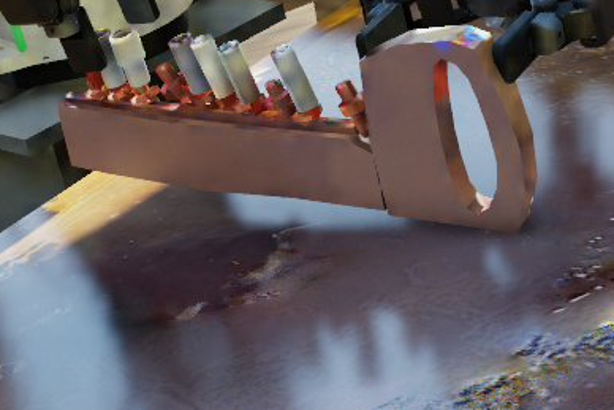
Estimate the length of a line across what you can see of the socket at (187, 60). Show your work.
True size: about 3.3 cm
Edge pixels: (178, 35), (200, 93)
Apparent size = sqrt((200 - 178)^2 + (93 - 35)^2) = 62 px
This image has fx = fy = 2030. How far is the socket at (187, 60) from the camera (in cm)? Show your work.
Depth = focal length * true size / apparent size = 2030 * 3.3 / 62 = 108.0 cm
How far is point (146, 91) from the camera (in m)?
1.126
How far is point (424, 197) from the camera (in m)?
1.031
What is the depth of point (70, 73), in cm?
137.2
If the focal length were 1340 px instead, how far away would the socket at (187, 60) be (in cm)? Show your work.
Depth = focal length * true size / apparent size = 1340 * 3.3 / 62 = 71.3 cm
